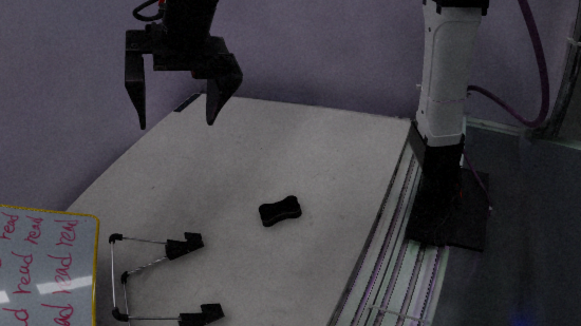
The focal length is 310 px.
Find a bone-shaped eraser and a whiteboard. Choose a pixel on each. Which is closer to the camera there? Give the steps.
Bone-shaped eraser: pixel (287, 209), depth ≈ 53.9 cm
Whiteboard: pixel (57, 252), depth ≈ 36.0 cm
Depths: 36.0 < 53.9
Closer to the camera: whiteboard
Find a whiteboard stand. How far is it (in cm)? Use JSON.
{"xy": [205, 319], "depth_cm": 40.4}
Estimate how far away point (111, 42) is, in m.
0.703
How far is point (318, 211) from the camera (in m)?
0.550
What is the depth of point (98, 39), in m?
0.665
